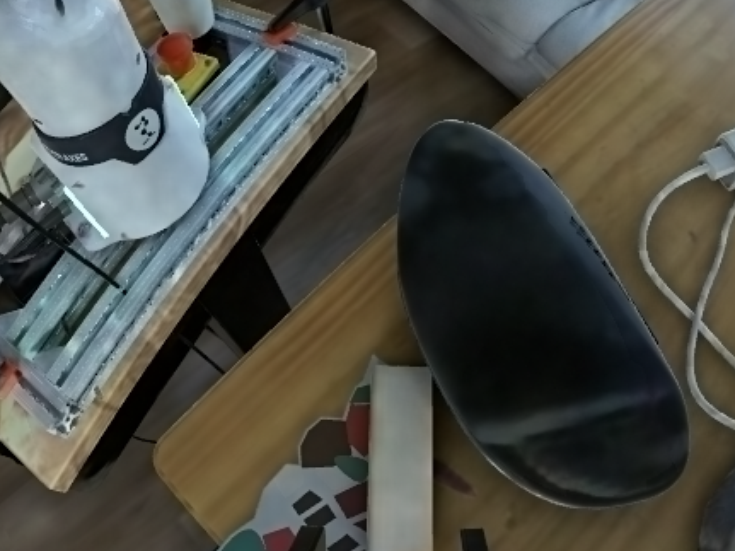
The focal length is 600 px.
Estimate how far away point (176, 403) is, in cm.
117.9
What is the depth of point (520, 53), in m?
1.35
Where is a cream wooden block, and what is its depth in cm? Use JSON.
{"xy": [403, 505], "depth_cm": 21.4}
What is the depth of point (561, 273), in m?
0.20
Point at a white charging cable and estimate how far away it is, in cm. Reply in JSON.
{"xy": [710, 162], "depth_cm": 27.9}
